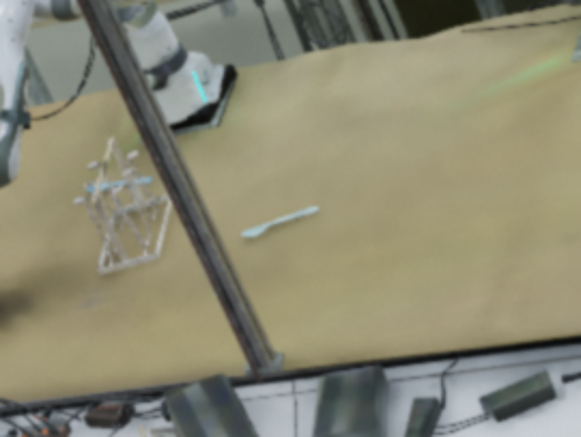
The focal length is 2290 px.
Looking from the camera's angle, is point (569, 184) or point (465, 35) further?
point (465, 35)

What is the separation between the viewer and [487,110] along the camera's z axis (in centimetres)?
463.0

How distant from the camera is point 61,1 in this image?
15.059ft

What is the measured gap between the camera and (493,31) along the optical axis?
16.096 ft

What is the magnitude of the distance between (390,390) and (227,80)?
1.36 meters

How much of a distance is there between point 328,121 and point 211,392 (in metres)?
0.94

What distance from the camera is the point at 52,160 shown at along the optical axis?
5200 millimetres

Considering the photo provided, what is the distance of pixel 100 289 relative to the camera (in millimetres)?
4621

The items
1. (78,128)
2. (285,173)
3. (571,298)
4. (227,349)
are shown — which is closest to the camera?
(571,298)

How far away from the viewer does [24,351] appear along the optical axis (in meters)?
4.53

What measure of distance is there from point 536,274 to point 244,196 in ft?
2.78

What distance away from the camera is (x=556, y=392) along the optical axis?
3793 mm

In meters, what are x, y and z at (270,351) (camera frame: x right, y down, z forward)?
(-0.037, 0.241, 4.130)

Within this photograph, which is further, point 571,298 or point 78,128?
point 78,128

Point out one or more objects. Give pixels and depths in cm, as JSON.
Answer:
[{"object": "white cup rack", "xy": [125, 175], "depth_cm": 464.4}, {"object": "power supply", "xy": [353, 395], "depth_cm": 392.4}]

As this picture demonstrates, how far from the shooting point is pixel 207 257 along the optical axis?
4.02 metres

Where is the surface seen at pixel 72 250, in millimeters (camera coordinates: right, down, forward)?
(-459, 68, 4804)

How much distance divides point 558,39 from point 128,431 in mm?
1280
